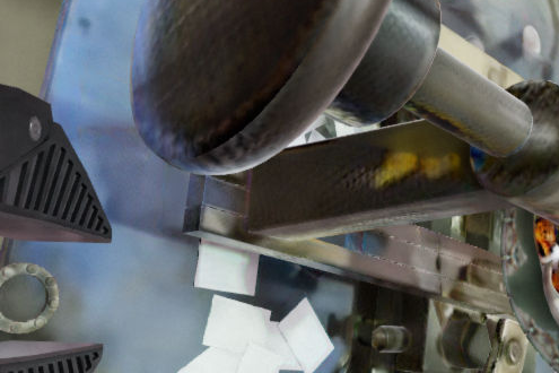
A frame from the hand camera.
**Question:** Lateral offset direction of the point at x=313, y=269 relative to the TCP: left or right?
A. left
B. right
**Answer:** B

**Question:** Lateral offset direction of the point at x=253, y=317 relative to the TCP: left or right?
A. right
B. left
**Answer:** A

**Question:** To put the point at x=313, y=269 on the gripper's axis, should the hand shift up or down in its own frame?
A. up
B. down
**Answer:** A

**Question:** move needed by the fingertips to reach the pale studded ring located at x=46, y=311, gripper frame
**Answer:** 0.009 m left, then 0.006 m down, then 0.010 m forward

